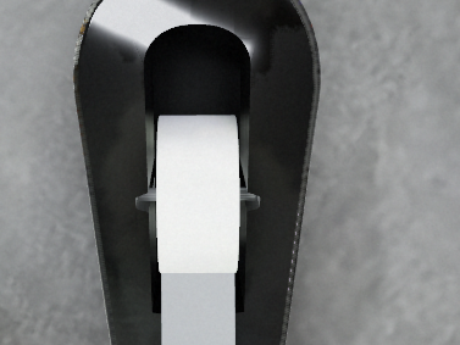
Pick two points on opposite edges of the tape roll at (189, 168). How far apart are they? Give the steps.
True span ≈ 3.9 cm
Edge pixels: (197, 116), (197, 273)
Span in pixels = 273 - 116 = 157 px
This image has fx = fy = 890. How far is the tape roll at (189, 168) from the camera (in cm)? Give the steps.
Distance from the camera = focal length * true span / span in pixels = 890 * 3.9 / 157 = 22.1 cm
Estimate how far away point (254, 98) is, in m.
0.208
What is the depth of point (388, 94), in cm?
26.8
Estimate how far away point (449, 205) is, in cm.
27.9
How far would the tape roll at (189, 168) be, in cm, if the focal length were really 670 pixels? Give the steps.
Distance from the camera = focal length * true span / span in pixels = 670 * 3.9 / 157 = 16.6 cm
